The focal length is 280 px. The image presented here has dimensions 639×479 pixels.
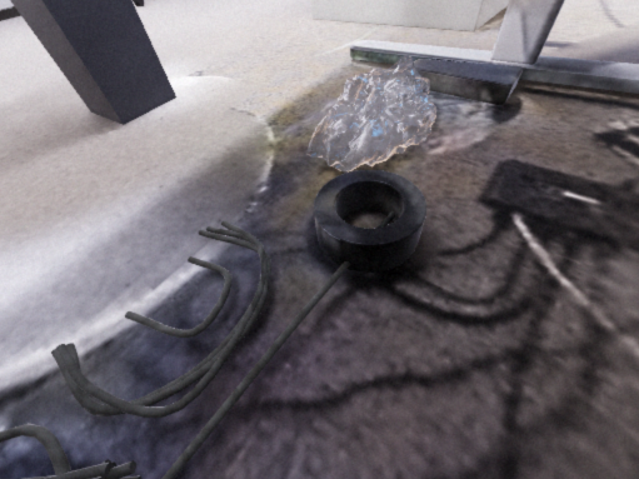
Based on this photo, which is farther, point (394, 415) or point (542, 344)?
point (542, 344)

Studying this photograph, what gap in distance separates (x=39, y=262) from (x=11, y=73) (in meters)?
1.012

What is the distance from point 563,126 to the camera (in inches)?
18.04

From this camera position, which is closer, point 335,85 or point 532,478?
point 532,478

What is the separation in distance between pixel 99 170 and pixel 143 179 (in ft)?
0.333

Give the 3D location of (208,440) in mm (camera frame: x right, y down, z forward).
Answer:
(-90, 163, 213)

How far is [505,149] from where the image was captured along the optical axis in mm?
432

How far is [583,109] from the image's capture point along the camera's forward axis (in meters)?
0.487

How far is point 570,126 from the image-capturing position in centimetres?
45.6

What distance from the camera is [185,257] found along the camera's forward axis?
0.344 m

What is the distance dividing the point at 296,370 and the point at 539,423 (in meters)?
0.194

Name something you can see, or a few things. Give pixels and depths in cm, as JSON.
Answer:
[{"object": "clear plastic bag", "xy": [378, 110], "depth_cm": 42.1}]

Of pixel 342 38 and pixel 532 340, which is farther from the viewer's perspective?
pixel 342 38

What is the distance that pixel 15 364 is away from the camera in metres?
0.269

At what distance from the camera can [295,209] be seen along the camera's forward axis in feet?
1.259

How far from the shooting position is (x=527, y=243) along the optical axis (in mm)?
314

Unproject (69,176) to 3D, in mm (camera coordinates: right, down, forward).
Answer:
(-436, -105, 488)

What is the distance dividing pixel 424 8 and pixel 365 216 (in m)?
0.802
